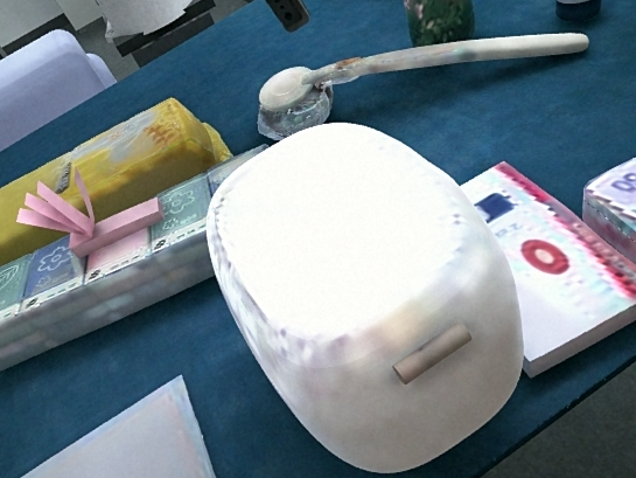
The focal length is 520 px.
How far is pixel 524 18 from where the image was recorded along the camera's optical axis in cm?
51.4

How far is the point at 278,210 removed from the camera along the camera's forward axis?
241mm

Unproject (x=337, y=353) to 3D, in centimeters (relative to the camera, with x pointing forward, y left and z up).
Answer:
(18.3, -0.7, -4.0)

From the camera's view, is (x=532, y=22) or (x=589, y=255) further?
(x=532, y=22)

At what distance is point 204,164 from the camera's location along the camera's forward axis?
490 mm

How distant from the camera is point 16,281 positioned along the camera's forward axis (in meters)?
0.41

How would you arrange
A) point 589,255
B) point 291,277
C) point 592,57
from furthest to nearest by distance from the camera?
point 592,57 > point 589,255 > point 291,277

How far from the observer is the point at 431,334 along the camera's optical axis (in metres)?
0.19

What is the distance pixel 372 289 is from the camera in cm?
19.5

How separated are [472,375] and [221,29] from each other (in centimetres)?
68.4

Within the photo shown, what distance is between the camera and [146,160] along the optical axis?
47.2cm

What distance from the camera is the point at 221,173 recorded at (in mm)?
416

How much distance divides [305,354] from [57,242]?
0.32 m

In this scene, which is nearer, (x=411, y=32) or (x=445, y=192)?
(x=445, y=192)

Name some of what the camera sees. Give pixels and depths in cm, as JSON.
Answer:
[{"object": "white rounded container", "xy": [354, 310], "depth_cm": 19.1}]

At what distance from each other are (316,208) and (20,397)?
30.2 centimetres

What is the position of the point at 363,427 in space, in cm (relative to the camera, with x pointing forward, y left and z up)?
(19.0, -1.6, -6.9)

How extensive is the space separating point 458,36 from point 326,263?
0.37 m
